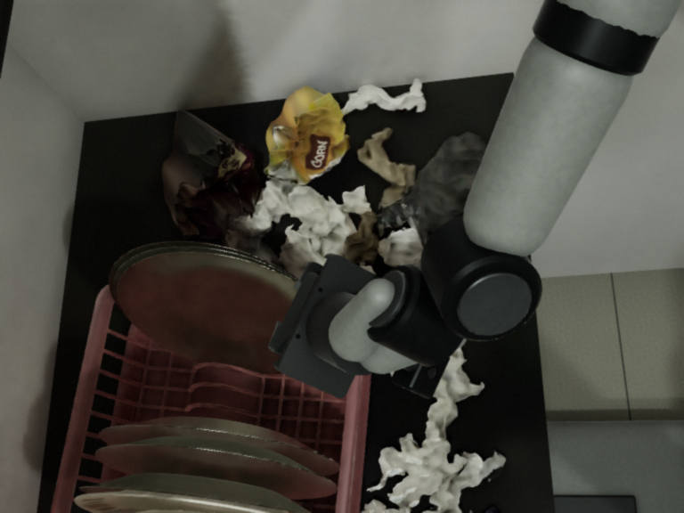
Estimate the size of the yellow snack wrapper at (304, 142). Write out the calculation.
Actual size ≈ 12.4 cm
Edge pixels: (280, 180), (334, 99)
Size in pixels = sqrt((334 - 280)^2 + (180 - 99)^2) = 97 px
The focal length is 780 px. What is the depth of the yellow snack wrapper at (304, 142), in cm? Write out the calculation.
Depth = focal length * actual size / size in pixels = 780 * 12.4 / 97 = 99.7 cm
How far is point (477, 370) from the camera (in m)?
0.897
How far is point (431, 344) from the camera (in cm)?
51.6
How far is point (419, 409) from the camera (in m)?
0.894
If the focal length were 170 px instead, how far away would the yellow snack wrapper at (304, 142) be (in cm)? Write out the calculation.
Depth = focal length * actual size / size in pixels = 170 * 12.4 / 97 = 21.7 cm
